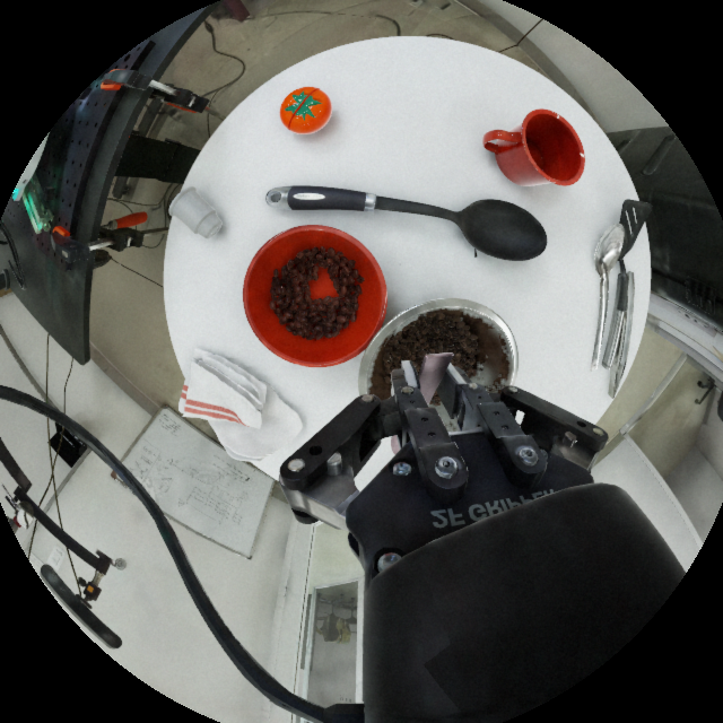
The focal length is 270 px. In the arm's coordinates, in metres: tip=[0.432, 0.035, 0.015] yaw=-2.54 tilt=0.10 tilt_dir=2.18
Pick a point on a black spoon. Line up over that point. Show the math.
Black spoon: at (490, 232)
Spot straight below the gripper: (401, 317)
Offset right in the image ≈ 0.127 m
Offset up in the image ≈ 0.089 m
Image right, in the arm's axes = (cos(yaw), sin(yaw)) = (cos(-2.54), sin(-2.54)) = (-0.824, -0.566)
Image up, in the arm's axes = (-sin(yaw), cos(yaw)) = (0.566, -0.824)
Move = offset right × image right + offset up × image up = 0.127 × (-0.824, -0.566) + 0.089 × (0.566, -0.824) = (-0.054, -0.145) m
Goal = tip + move = (0.432, 0.035) + (-0.054, -0.145) = (0.378, -0.110) m
Length of the move = √((-0.054)² + (-0.145)²) = 0.155 m
Lined up before moving (within 0.02 m)? 0.155 ≥ 0.02, so no
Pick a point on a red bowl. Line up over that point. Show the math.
Red bowl: at (320, 354)
Spot straight below the gripper: (401, 317)
Offset right in the image ≈ -0.095 m
Offset up in the image ≈ -0.055 m
Image right, in the arm's axes = (cos(yaw), sin(yaw)) = (cos(-2.54), sin(-2.54)) = (-0.824, -0.566)
Image up, in the arm's axes = (-sin(yaw), cos(yaw)) = (0.566, -0.824)
Move = offset right × image right + offset up × image up = -0.095 × (-0.824, -0.566) + (-0.055) × (0.566, -0.824) = (0.047, 0.099) m
Goal = tip + move = (0.432, 0.035) + (0.047, 0.099) = (0.479, 0.134) m
Length of the move = √(0.047² + 0.099²) = 0.110 m
Lined up before moving (within 0.02 m)? 0.110 ≥ 0.02, so no
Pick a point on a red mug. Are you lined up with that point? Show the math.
Red mug: at (547, 145)
Spot straight below the gripper: (401, 317)
Offset right in the image ≈ 0.205 m
Offset up in the image ≈ 0.221 m
Image right, in the arm's axes = (cos(yaw), sin(yaw)) = (cos(-2.54), sin(-2.54)) = (-0.824, -0.566)
Image up, in the arm's axes = (-sin(yaw), cos(yaw)) = (0.566, -0.824)
Move = offset right × image right + offset up × image up = 0.205 × (-0.824, -0.566) + 0.221 × (0.566, -0.824) = (-0.044, -0.298) m
Goal = tip + move = (0.432, 0.035) + (-0.044, -0.298) = (0.388, -0.263) m
Length of the move = √((-0.044)² + (-0.298)²) = 0.301 m
Lined up (within 0.02 m)? 0.301 ≥ 0.02, so no
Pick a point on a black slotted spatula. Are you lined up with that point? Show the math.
Black slotted spatula: at (617, 310)
Spot straight below the gripper: (401, 317)
Offset right in the image ≈ 0.402 m
Offset up in the image ≈ -0.002 m
Image right, in the arm's axes = (cos(yaw), sin(yaw)) = (cos(-2.54), sin(-2.54)) = (-0.824, -0.566)
Image up, in the arm's axes = (-sin(yaw), cos(yaw)) = (0.566, -0.824)
Move = offset right × image right + offset up × image up = 0.402 × (-0.824, -0.566) + (-0.002) × (0.566, -0.824) = (-0.332, -0.226) m
Goal = tip + move = (0.432, 0.035) + (-0.332, -0.226) = (0.100, -0.191) m
Length of the move = √((-0.332)² + (-0.226)²) = 0.402 m
Lined up (within 0.02 m)? 0.402 ≥ 0.02, so no
